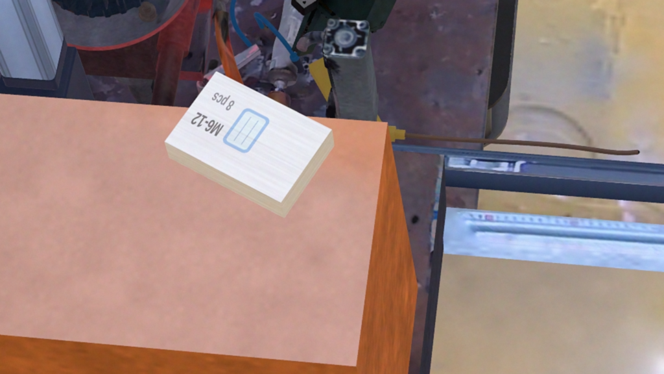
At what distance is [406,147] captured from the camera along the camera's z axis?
230.2cm

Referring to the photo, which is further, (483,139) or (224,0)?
(483,139)

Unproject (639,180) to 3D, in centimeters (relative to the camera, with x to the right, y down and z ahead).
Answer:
(36.0, -0.7, 226.7)

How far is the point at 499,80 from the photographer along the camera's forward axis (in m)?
2.83

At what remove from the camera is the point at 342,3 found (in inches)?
87.64

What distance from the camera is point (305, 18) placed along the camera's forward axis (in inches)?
89.94

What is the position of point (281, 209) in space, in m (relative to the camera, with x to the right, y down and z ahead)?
(-0.046, 0.020, 1.742)

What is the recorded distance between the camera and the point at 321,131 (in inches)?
69.34

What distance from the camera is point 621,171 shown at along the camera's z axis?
7.465 feet

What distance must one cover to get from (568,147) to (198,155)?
0.70 meters

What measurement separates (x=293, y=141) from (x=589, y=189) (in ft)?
2.07

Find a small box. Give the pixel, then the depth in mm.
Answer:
[258, 167], 1748 mm

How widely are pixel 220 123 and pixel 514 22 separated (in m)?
1.30

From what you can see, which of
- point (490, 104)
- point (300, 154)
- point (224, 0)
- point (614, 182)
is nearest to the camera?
point (300, 154)

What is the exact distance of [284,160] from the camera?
175.0 centimetres

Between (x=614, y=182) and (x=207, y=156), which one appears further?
(x=614, y=182)

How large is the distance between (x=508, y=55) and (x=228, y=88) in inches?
44.08

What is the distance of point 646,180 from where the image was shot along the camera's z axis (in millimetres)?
2267
